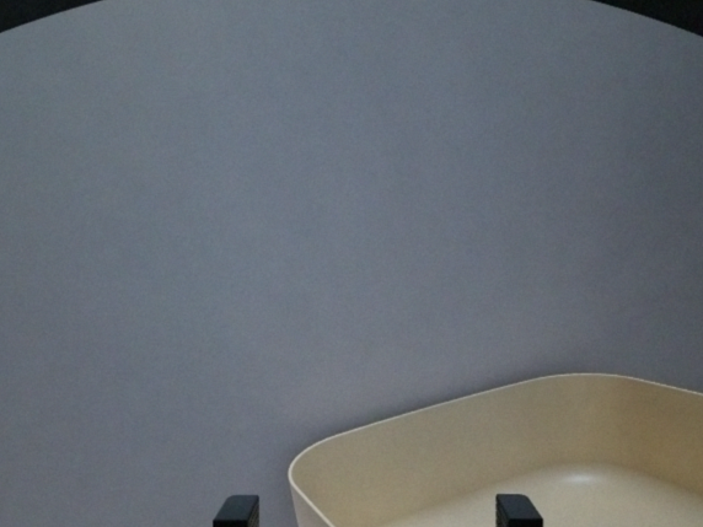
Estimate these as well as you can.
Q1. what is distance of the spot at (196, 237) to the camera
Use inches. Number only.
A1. 15.0

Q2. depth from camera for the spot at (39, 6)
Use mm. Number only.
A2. 16

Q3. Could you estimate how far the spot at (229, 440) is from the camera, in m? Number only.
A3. 0.394

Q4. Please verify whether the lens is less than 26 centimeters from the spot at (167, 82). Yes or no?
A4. No

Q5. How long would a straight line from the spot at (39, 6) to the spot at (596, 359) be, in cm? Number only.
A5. 53.9

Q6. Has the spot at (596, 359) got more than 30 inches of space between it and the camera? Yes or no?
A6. No

